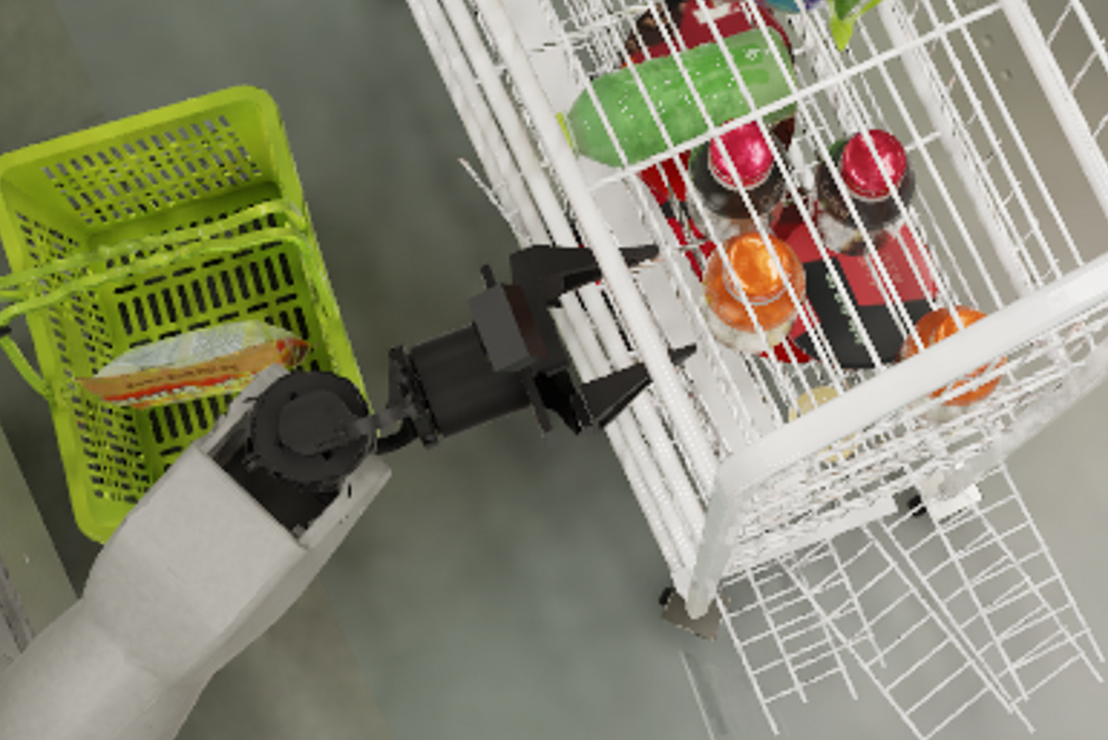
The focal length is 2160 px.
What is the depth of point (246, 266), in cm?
200.6
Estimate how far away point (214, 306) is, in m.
2.00
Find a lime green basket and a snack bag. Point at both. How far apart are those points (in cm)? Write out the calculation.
Lime green basket: at (38, 191), depth ≈ 188.8 cm
Snack bag: at (205, 364), depth ≈ 179.5 cm
Gap across the image ≈ 22.9 cm
Depth gap = 188.8 - 179.5 = 9.3 cm
Total distance = √(gap across the image² + depth gap²) = √(22.9² + 9.3²) = 24.7 cm
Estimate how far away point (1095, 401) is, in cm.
202.9
